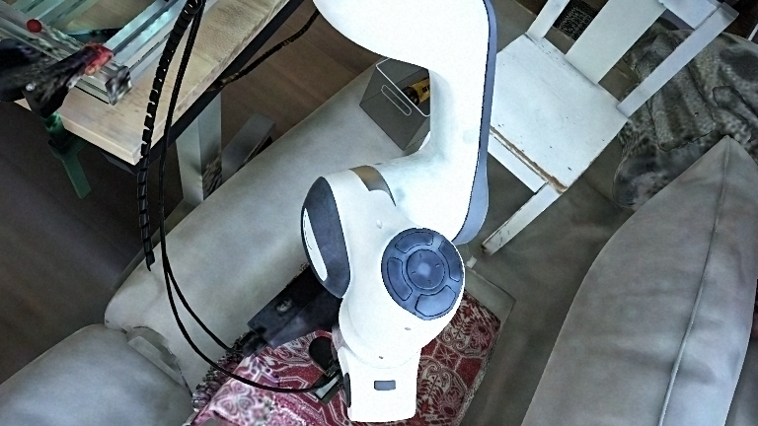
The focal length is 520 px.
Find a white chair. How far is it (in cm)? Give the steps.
Position in the image: (547, 113)
Edges: (515, 39), (614, 136)
Size in the image = sqrt((614 - 515)**2 + (136 - 39)**2) = 139 px
Real size ~ 27.0 cm
Distance = focal length * real size / size in the image = 520 * 27.0 / 139 = 101.0 cm
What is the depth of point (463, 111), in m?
0.429
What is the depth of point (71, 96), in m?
0.642
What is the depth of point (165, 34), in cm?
69.2
